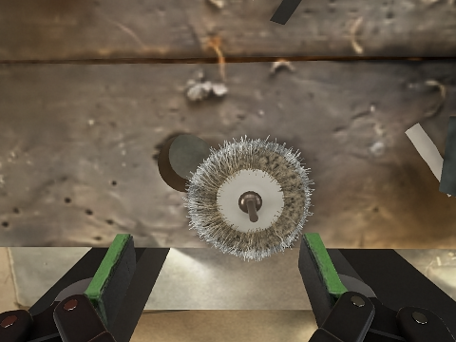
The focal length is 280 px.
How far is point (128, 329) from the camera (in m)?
0.570
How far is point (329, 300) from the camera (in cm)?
10.5
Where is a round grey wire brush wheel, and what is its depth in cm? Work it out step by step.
Position in the image: (272, 188)
Opposite edges: (187, 190), (310, 206)
Apparent size = sqrt((310 - 187)**2 + (206 - 190)**2) = 124 px
True size ~ 9.8 cm
Distance from the camera = focal length * true size / apparent size = 280 * 9.8 / 124 = 22.1 cm
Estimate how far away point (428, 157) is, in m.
0.216
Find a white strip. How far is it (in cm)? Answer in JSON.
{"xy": [434, 156], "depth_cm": 21.6}
